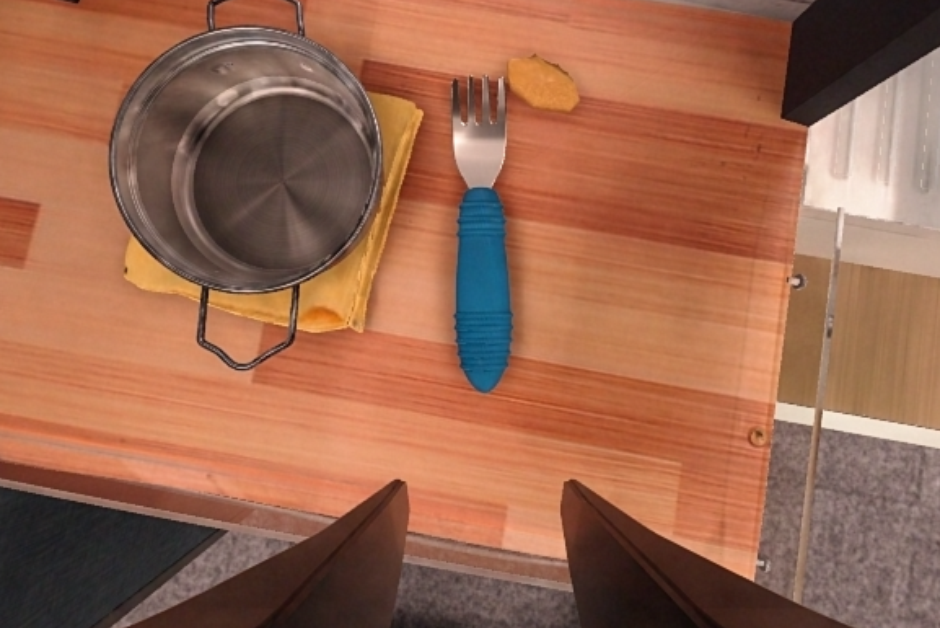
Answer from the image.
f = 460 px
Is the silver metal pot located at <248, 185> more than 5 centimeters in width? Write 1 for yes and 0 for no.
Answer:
1
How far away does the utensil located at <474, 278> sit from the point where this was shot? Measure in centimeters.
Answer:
18.5 centimeters.
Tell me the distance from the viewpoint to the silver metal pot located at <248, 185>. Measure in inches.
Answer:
7.7 inches.
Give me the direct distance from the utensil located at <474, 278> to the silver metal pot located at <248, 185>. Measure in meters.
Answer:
0.105 meters.
